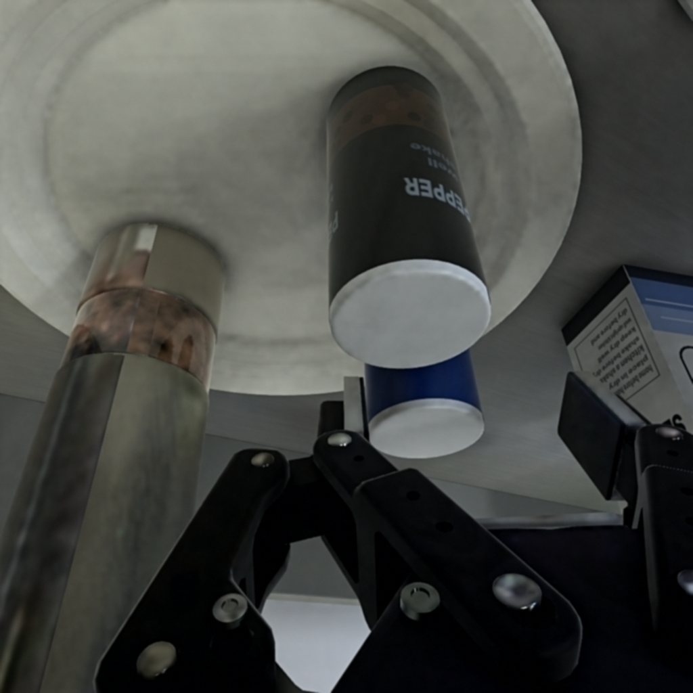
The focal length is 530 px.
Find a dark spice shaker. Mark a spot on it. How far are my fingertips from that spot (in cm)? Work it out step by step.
Where the fingertips would meet: pixel (458, 395), depth ≈ 16.9 cm
Dark spice shaker: pixel (431, 288), depth ≈ 12.0 cm
Forward = object depth - fingertip depth = 12.0 - 16.9 = -4.9 cm
Right of the fingertips ≈ -1.7 cm
Down from the fingertips ≈ -2.9 cm
Distance = √(forward² + right² + down²) = √((-4.9)² + (-1.7)² + (-2.9)²) = 5.9 cm
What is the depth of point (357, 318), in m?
0.128
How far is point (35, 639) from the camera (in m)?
0.125
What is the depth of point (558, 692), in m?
0.066
